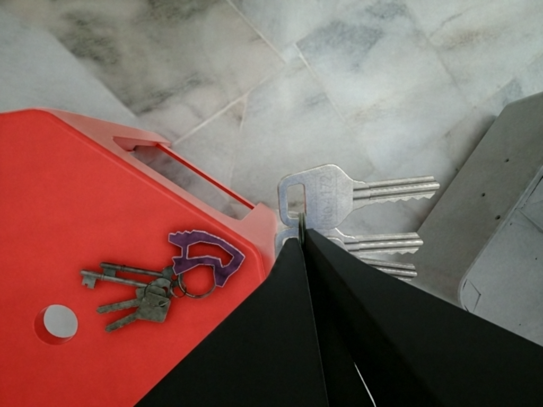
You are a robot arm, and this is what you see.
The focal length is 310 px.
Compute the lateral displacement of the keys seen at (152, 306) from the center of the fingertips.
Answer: left by 4.1 in
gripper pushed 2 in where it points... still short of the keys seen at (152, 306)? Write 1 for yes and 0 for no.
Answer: 1
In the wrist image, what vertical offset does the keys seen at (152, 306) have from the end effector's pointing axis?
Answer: down by 5.1 in
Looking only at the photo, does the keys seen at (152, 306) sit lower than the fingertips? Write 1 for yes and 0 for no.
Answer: 1
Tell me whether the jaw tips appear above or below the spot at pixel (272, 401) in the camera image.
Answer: above
